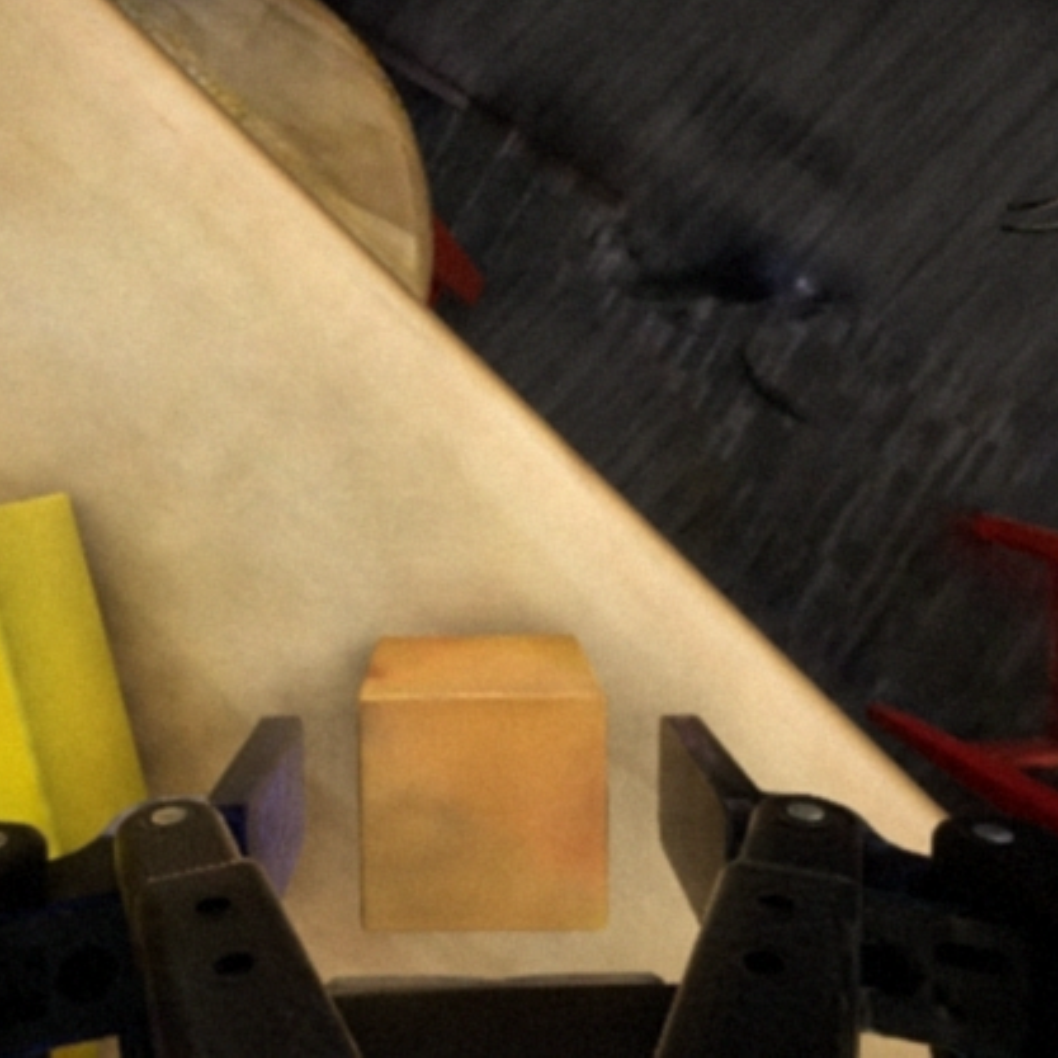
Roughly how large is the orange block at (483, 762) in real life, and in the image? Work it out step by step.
Physical size ≈ 4.7 cm
Endpoints: (483, 637), (483, 931)
Apparent size = 931 − 637 = 294 px
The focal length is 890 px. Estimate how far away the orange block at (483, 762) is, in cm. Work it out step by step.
Distance = focal length × physical size ÷ apparent size = 890 × 4.7 ÷ 294 = 14.2 cm
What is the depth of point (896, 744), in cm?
115.1
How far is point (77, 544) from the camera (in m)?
0.17
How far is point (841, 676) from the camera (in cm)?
114.8
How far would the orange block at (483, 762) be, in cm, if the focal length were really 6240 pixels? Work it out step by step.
Distance = focal length × physical size ÷ apparent size = 6240 × 4.7 ÷ 294 = 99.8 cm
